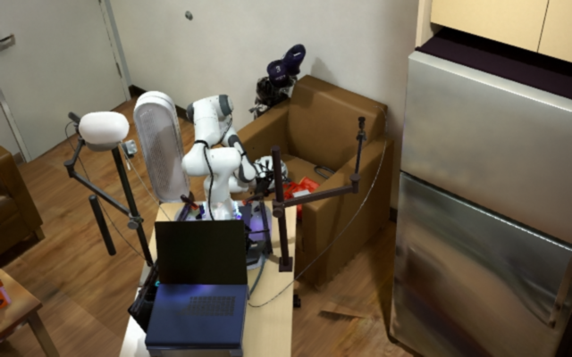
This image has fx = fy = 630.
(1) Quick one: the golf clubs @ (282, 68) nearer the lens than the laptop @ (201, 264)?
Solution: no
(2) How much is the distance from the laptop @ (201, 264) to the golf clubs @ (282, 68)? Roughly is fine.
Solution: about 1.3 m
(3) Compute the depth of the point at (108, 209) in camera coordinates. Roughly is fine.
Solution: about 4.2 m
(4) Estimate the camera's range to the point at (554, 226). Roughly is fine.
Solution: about 2.2 m
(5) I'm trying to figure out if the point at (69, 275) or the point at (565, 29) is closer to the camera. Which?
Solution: the point at (565, 29)
